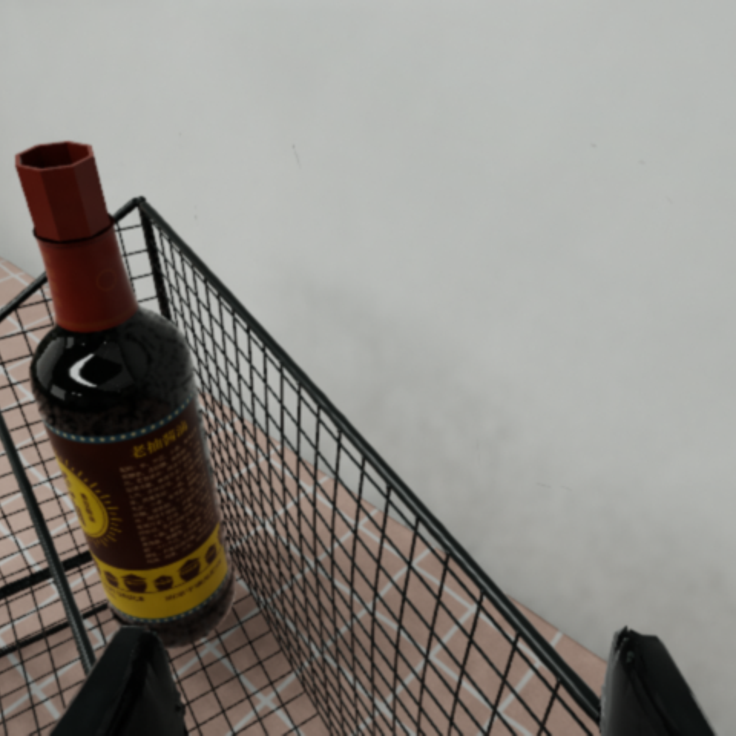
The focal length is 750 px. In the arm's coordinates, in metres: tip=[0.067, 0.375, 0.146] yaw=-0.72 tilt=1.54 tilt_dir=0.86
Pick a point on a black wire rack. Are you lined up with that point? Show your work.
Black wire rack: pixel (407, 496)
Where the gripper would land if lowered vertically: below the image
Error right in the image ≈ 0.003 m
Error up in the image ≈ 0.071 m
Image right, in the arm's axes = (cos(yaw), sin(yaw)) = (cos(-0.72), sin(-0.72)) = (0.752, -0.659)
Image up, in the arm's axes = (-sin(yaw), cos(yaw)) = (0.659, 0.752)
Move = error right × image right + error up × image up = 0.003 × (0.752, -0.659) + 0.071 × (0.659, 0.752) = (0.049, 0.051) m
Target = tip + move = (0.067, 0.375) + (0.049, 0.051) = (0.116, 0.426) m
Distance to move = √(0.049² + 0.051²) = 0.071 m
Lined up (within 0.02 m)? 0.071 ≥ 0.02, so no
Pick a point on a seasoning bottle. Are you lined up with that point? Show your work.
Seasoning bottle: pixel (160, 575)
Where the gripper would land if lowered vertically: below the image
Error right in the image ≈ -0.103 m
Error up in the image ≈ 0.148 m
Image right, in the arm's axes = (cos(yaw), sin(yaw)) = (cos(-0.72), sin(-0.72)) = (0.752, -0.659)
Image up, in the arm's axes = (-sin(yaw), cos(yaw)) = (0.659, 0.752)
Move = error right × image right + error up × image up = -0.103 × (0.752, -0.659) + 0.148 × (0.659, 0.752) = (0.020, 0.179) m
Target = tip + move = (0.067, 0.375) + (0.020, 0.179) = (0.087, 0.554) m
Distance to move = √(0.020² + 0.179²) = 0.180 m
Lined up (within 0.02 m)? 0.180 ≥ 0.02, so no
